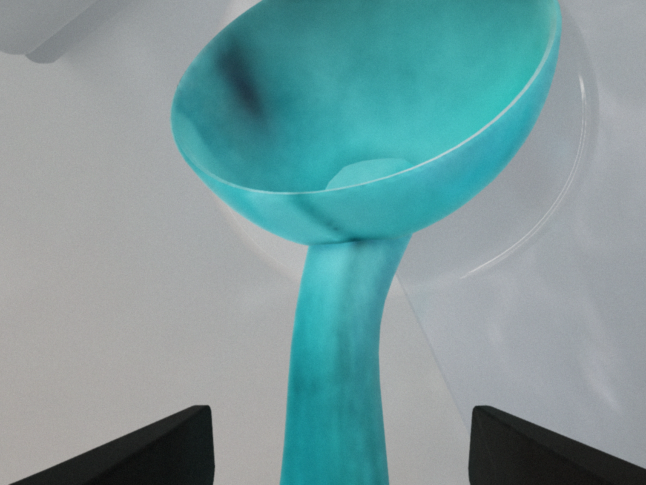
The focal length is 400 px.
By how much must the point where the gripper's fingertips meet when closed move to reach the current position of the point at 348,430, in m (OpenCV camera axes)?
(0.002, 0.001, 0.006)

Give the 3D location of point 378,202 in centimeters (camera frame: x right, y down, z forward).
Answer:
(1.1, -0.8, 7.8)

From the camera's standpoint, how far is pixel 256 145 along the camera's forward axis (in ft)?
0.45

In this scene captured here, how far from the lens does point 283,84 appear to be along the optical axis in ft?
0.47

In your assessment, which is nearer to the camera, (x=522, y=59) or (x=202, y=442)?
(x=202, y=442)

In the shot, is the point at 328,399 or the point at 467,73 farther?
the point at 467,73

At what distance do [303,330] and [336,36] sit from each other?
0.11 metres

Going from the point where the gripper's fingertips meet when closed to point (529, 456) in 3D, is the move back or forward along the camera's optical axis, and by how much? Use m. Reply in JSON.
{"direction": "back", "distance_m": 0.022}

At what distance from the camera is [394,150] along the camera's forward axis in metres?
0.14

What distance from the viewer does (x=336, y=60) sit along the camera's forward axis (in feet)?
0.48

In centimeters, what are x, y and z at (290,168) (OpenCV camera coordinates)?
(-1.1, -2.6, 14.0)

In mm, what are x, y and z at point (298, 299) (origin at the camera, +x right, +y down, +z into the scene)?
(-6, 13, 91)

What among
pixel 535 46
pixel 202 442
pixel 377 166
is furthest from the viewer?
pixel 377 166

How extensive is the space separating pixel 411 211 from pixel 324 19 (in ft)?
0.30

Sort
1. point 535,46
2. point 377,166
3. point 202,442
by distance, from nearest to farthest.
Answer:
point 202,442
point 535,46
point 377,166

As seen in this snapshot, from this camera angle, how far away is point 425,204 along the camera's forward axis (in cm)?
8.2

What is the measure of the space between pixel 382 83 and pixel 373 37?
0.61 inches

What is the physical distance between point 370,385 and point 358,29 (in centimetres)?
12.0

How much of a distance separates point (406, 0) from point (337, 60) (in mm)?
30

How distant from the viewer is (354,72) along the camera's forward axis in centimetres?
14.7

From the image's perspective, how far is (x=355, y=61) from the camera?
0.478 feet

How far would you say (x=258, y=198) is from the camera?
8.1 centimetres

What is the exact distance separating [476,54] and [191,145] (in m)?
0.09

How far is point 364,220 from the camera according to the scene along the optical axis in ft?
0.27

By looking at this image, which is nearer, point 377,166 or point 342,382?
point 342,382

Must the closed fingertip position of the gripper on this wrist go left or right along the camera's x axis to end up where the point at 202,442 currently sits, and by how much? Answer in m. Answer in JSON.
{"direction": "left", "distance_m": 0.022}

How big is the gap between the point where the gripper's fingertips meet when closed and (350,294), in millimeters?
28
